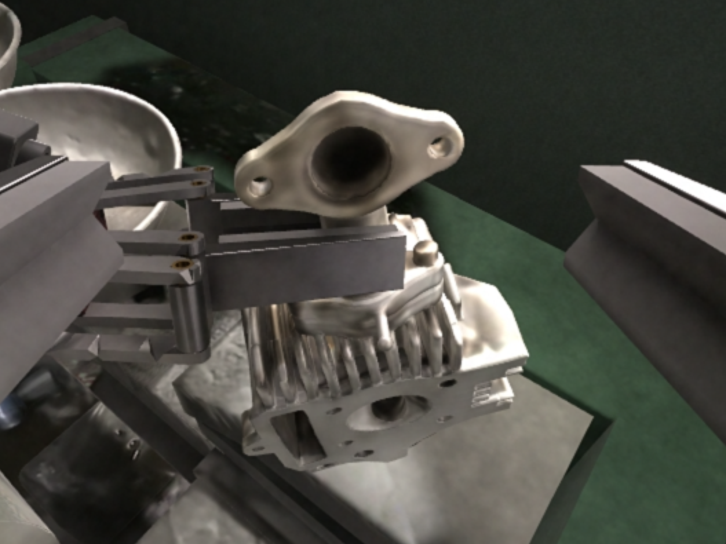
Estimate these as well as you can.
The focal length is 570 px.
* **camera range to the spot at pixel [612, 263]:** 9.4 cm
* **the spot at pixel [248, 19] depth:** 135.6 cm
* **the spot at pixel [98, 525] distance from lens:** 120.2 cm
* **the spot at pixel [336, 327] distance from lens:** 22.2 cm
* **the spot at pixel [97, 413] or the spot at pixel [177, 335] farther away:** the spot at pixel [97, 413]
